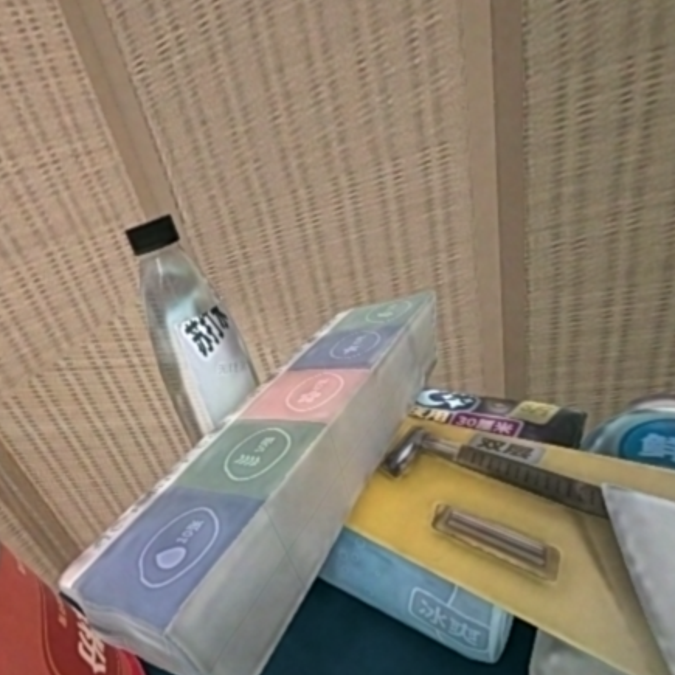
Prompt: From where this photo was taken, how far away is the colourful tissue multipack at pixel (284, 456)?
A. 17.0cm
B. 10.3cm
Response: A

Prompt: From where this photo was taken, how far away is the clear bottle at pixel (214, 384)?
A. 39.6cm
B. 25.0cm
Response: B

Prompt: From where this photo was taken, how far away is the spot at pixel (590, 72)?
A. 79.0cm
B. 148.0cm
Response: A

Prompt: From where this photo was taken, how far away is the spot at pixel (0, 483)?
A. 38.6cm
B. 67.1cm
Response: B

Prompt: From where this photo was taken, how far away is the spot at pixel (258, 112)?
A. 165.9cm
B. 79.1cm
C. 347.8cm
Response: B

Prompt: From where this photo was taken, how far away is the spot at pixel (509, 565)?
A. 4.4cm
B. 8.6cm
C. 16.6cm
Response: C

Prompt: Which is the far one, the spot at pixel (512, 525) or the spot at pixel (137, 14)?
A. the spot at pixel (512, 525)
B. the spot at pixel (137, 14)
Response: B

